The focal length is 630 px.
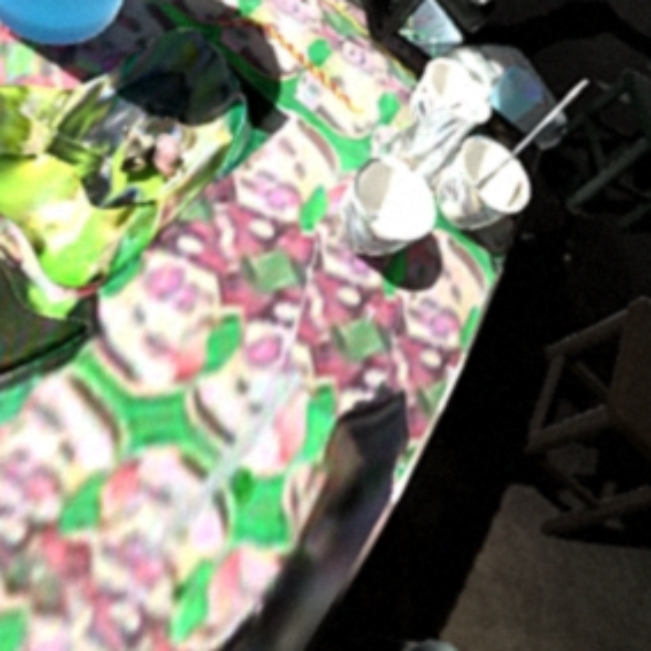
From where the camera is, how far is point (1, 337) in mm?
333

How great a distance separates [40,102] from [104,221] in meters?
0.092

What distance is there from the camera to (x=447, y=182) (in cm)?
50.4

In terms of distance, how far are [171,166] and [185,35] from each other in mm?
116

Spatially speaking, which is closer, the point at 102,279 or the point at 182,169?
the point at 102,279

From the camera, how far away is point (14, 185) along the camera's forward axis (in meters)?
0.355

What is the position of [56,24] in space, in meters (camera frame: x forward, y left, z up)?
(0.380, 0.189, 0.208)

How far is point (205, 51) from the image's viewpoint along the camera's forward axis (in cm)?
43.9

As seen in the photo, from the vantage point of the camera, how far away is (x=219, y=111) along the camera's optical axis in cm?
43.8

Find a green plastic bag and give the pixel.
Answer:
(97, 146)

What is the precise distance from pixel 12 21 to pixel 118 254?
0.194m

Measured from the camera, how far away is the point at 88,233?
36.7cm

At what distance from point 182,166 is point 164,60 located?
0.280 feet

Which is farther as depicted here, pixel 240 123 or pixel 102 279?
pixel 240 123

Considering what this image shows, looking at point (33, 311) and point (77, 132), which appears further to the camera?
point (77, 132)

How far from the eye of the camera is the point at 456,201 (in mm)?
500

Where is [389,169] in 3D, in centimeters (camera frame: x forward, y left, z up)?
(45.9, -4.9, 11.4)

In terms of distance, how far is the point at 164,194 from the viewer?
40.4 cm

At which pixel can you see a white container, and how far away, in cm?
[406, 203], 47.8 cm
